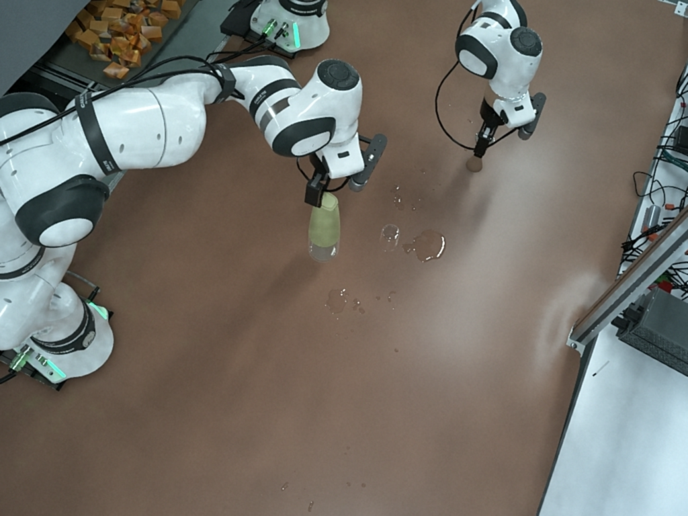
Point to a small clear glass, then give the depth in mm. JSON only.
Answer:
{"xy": [387, 237], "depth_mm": 1574}

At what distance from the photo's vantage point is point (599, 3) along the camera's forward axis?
205.5 cm

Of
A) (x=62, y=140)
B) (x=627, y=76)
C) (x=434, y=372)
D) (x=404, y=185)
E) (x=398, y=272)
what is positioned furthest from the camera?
(x=627, y=76)

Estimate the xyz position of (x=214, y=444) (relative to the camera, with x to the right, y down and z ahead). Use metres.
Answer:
(-0.269, 0.388, 1.396)

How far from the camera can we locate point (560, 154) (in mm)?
1786

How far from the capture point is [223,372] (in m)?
1.47

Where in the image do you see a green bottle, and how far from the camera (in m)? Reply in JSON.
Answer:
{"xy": [326, 231], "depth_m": 1.470}

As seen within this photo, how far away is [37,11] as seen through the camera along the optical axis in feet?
6.79

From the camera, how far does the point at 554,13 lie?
6.642 feet

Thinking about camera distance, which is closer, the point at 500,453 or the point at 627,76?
the point at 500,453

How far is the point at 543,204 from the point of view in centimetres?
171.1

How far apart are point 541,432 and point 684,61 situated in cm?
122.5

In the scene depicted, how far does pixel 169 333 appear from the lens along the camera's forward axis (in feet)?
4.92

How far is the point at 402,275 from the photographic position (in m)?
1.60

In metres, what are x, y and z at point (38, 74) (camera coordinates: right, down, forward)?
(-1.180, -0.710, 2.589)

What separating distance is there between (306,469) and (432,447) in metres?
0.27

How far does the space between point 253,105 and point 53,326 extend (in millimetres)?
541

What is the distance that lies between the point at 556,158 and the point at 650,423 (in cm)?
70.8

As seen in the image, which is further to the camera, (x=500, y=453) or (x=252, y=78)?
(x=500, y=453)
